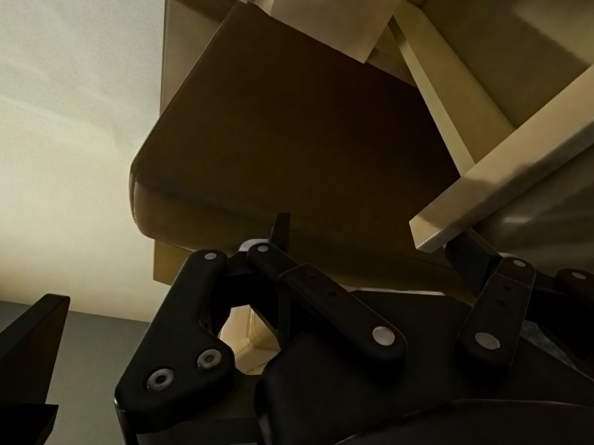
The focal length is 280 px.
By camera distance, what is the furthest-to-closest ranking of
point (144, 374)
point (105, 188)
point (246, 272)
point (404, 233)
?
point (105, 188)
point (404, 233)
point (246, 272)
point (144, 374)

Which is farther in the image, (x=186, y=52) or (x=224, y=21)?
(x=186, y=52)

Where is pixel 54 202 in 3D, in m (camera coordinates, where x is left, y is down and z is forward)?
(1.241, -0.120, 1.560)

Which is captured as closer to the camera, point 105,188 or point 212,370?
point 212,370

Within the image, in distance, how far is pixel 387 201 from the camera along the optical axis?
0.350 meters

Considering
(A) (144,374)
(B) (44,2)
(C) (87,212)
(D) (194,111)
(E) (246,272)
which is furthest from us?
(C) (87,212)

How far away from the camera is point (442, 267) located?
331 millimetres

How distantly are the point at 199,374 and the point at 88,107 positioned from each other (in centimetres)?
130.4

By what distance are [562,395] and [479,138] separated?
17.1cm

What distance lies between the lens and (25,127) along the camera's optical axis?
1.154m

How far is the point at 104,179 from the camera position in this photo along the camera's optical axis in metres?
1.377

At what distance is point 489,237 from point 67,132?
146.7 centimetres

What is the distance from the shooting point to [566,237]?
13.6cm

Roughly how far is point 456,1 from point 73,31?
1019mm

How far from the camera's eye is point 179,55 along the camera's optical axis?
28.04 inches

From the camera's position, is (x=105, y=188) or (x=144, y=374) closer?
(x=144, y=374)

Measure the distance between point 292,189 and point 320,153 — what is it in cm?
7.8

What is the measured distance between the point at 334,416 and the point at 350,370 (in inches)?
0.42

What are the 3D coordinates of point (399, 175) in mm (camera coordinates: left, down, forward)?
(-147, -69, 389)

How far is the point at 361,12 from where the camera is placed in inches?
9.89

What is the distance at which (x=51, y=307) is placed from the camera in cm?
28.7

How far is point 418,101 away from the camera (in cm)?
55.8

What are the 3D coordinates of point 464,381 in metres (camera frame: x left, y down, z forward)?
(-0.039, 0.036, 0.066)
